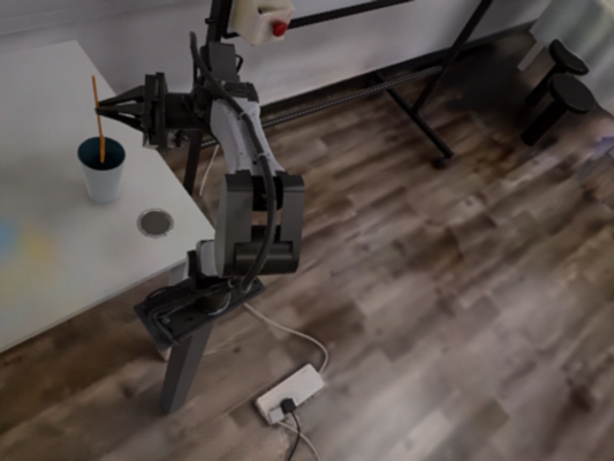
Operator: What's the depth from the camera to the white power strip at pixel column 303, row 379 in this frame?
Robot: 66.3 in.
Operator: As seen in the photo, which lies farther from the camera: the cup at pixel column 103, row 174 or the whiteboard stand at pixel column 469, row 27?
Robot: The farther one is the whiteboard stand.
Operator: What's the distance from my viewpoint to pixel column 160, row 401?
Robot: 60.6 in.
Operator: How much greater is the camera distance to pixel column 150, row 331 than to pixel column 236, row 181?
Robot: Around 12.8 in deeper.
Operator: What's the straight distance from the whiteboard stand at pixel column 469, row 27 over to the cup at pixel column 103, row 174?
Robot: Approximately 67.6 in.
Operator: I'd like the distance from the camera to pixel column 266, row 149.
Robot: 24.9 in.
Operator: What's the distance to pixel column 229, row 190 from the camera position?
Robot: 22.0 in, roughly.
